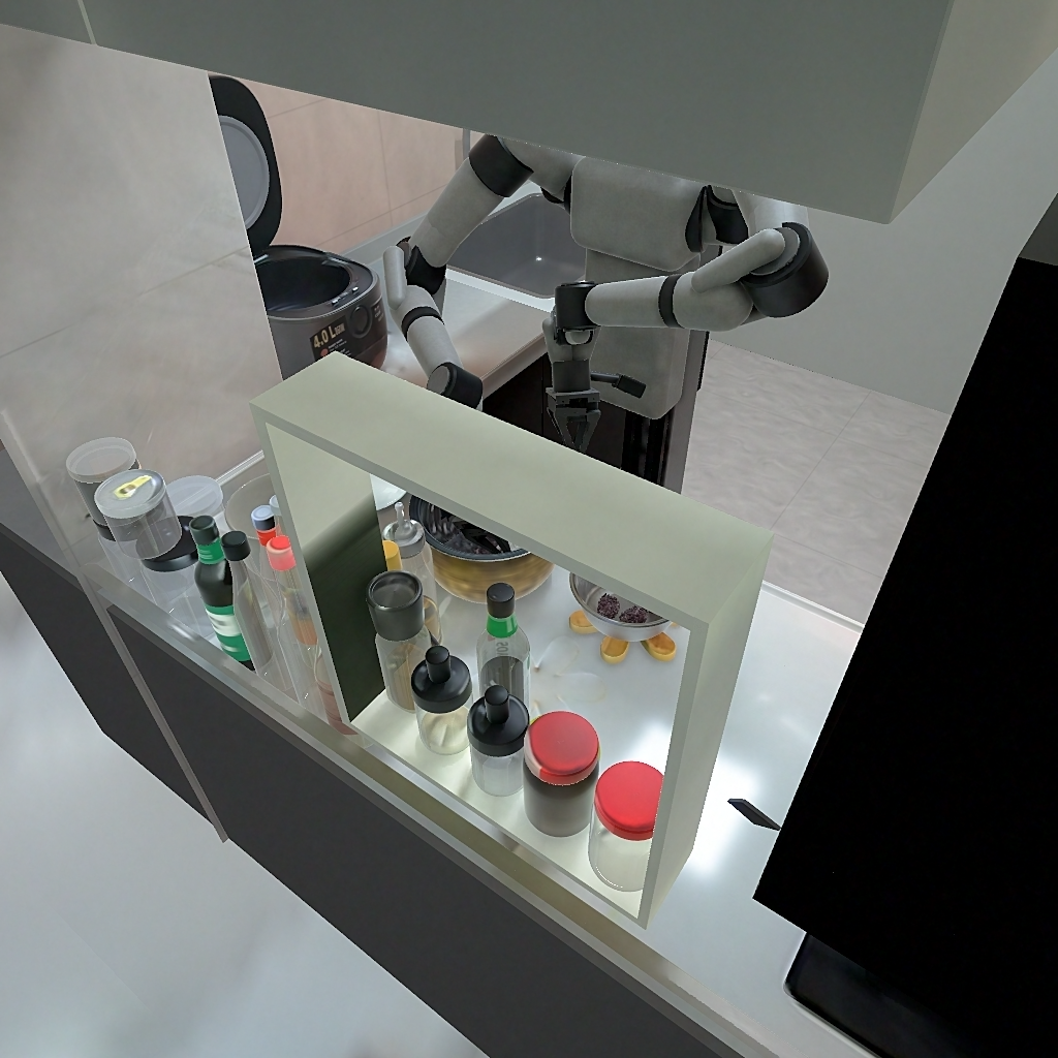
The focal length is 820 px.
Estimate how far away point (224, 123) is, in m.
1.504
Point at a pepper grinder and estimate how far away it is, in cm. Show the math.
Position in the image: (401, 623)
Opposite edges: (377, 647), (430, 635)
Size in pixels = sqrt((430 - 377)**2 + (647 - 635)**2) = 54 px
Real size ~ 5.7 cm
Depth = focal length * real size / size in pixels = 820 * 5.7 / 54 = 86.6 cm
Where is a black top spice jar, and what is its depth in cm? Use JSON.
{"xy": [490, 740], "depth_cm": 78.4}
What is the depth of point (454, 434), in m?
0.610
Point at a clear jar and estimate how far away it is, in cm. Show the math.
Position in the image: (129, 495)
Opposite edges: (121, 472), (155, 556)
Size in pixels = sqrt((155 - 121)**2 + (556 - 472)**2) = 91 px
Real size ~ 12.0 cm
Depth = focal length * real size / size in pixels = 820 * 12.0 / 91 = 108.1 cm
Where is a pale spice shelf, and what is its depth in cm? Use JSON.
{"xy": [721, 564], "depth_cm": 50.7}
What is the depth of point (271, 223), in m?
1.682
